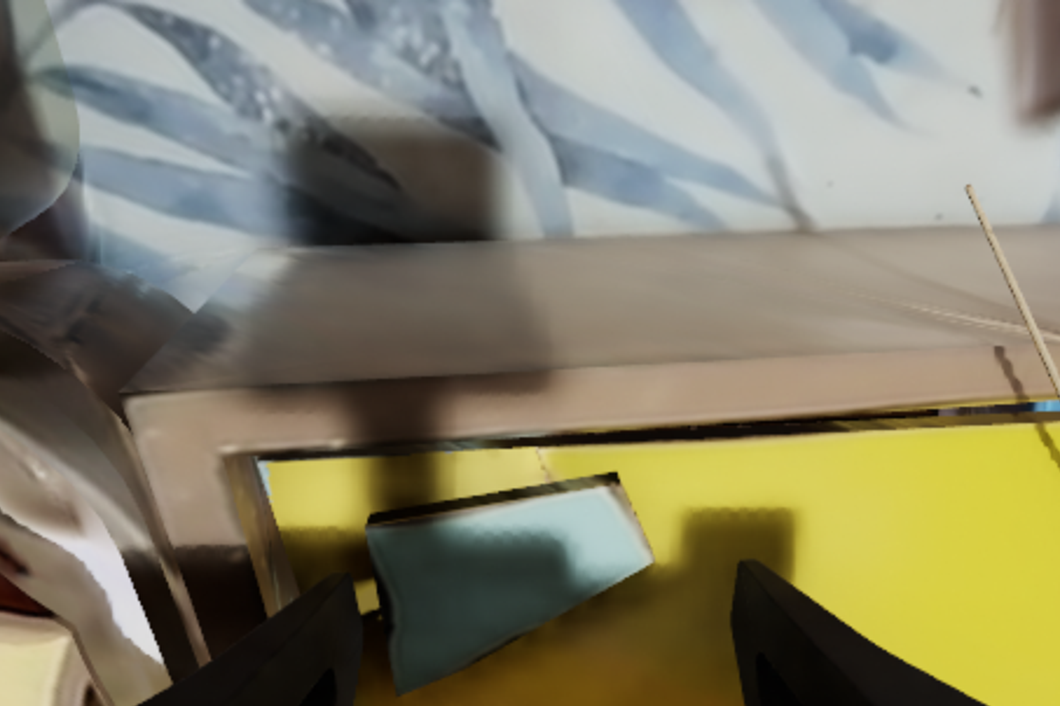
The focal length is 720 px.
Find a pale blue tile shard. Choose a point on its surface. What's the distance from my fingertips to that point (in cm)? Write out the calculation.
Where the fingertips would meet: pixel (548, 595), depth ≈ 11.7 cm
Pale blue tile shard: pixel (565, 550), depth ≈ 12.0 cm
Ahead = object depth − fingertip depth = 12.0 − 11.7 = 0.3 cm
Right of the fingertips ≈ 0.3 cm
Down from the fingertips ≈ -0.7 cm
Straight-line distance = √(ahead² + right² + down²) = √(0.3² + 0.3² + (-0.7)²) = 0.8 cm
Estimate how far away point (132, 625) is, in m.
0.15
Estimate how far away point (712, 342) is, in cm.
11.3
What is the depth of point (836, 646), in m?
0.08
